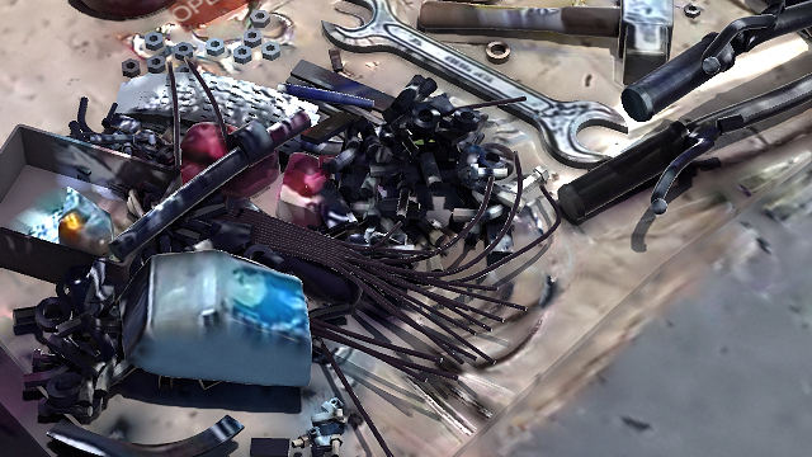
To pick up the grey-blue package, how wide is it across? Tell me briefly.
Something like 0.1 metres.
Farther one, the grey-blue package or the silver spanner? Tell me briefly.
The silver spanner is the more distant one.
